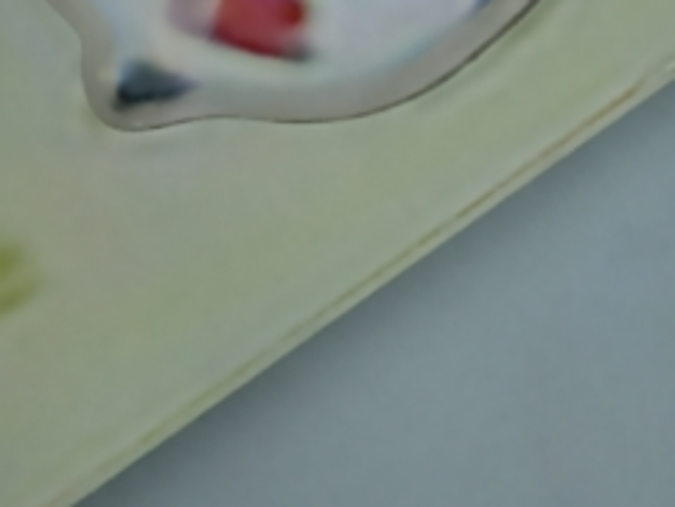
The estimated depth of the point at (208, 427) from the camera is 196 mm.
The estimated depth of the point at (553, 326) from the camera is 201 mm.
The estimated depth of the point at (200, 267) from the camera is 188 mm.
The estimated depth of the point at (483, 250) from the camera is 199 mm.
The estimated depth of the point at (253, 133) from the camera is 187 mm.
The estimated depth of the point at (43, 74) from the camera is 183 mm.
